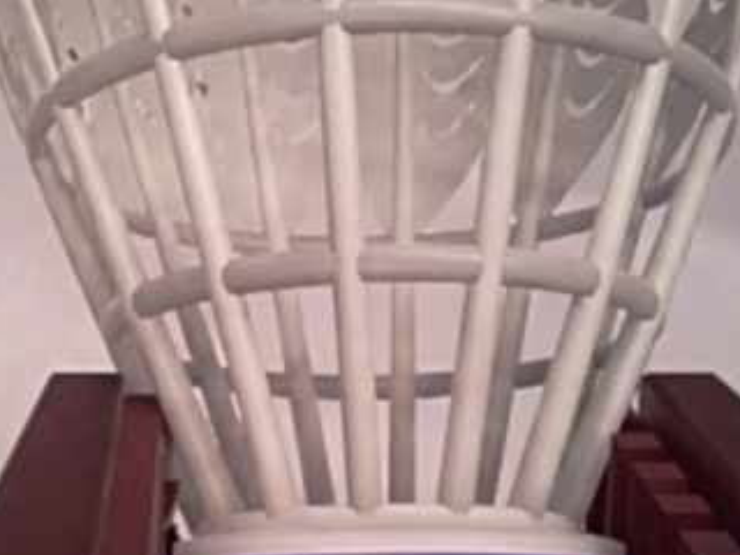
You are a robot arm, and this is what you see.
Q: Could you estimate how far the spot at pixel (130,142) is from the camera (centimeters)? Round it. Number only.
A: 11
Q: How far back from the lens is the spot at pixel (68,502) (centimeters)? Round it. Number only.
A: 7
Q: Relative to the camera, is the spot at pixel (389,542) farther off than the spot at pixel (1,267)?
A: no
Q: Estimate the distance between the camera and the spot at pixel (248,153). Measure in centimeters. Round it. Number only.
A: 11
Q: What's the depth of the spot at pixel (521,223) in this frame (centimeters)? Round it. Number only.
A: 11
Q: Straight-line distance, the spot at pixel (68,502) to the spot at pixel (130,142) (centimeters)? Round it. Number only.
A: 4
Q: Report the depth value at the spot at pixel (630,287). Measure in centimeters. Round it. Number only.
A: 8
